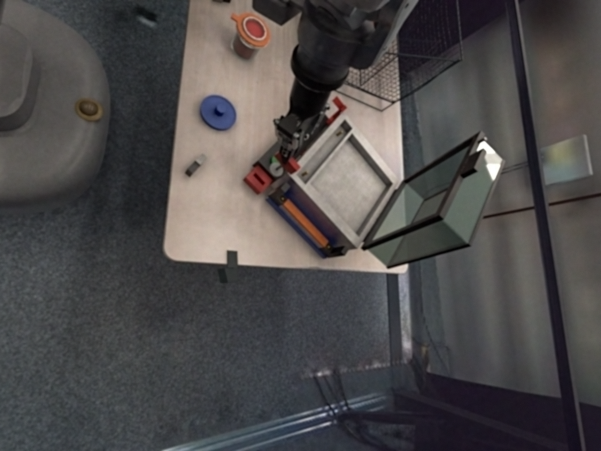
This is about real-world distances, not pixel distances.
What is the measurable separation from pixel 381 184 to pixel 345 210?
13.2 centimetres

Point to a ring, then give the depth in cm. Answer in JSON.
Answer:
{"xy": [238, 19], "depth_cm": 61.3}

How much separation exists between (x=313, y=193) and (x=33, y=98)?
0.735 m

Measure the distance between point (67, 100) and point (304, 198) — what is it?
707 mm

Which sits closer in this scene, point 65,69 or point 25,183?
point 25,183

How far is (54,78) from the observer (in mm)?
819

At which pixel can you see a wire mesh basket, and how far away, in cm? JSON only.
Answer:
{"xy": [362, 89], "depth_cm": 78.5}

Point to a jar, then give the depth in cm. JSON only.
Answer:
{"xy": [238, 48], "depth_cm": 64.8}

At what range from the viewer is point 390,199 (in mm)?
700

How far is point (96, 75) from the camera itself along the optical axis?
88.5 cm

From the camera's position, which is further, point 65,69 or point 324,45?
point 65,69

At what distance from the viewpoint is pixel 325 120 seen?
2.356ft

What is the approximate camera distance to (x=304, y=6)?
1.017ft

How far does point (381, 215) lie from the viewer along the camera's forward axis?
0.673 m

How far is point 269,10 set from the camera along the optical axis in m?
0.329

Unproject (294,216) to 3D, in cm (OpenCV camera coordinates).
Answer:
(-1.2, -1.8, 62.9)

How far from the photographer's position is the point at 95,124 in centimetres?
86.3

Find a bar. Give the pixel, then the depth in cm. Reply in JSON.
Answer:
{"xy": [282, 189], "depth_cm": 58.2}

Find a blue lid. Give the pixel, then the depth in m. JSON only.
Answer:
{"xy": [215, 106], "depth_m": 0.614}

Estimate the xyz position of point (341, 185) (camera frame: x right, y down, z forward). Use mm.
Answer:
(88, -86, 677)

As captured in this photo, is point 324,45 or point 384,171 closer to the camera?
point 324,45

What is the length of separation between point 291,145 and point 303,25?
0.161m
